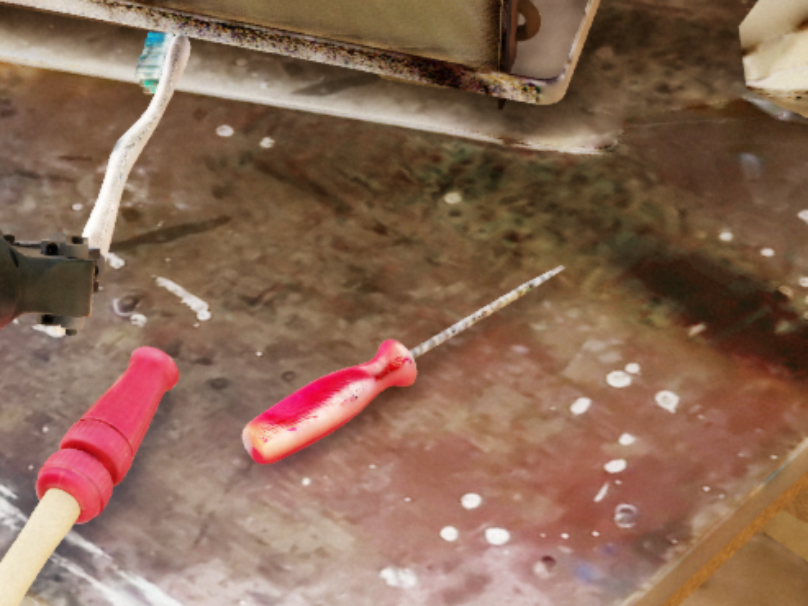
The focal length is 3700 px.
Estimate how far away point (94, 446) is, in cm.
168.2
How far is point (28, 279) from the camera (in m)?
1.563
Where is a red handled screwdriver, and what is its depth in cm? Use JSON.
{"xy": [333, 395], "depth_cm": 170.5}
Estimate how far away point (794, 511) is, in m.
2.416
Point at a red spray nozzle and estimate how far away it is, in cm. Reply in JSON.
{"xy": [133, 407], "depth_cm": 170.3}
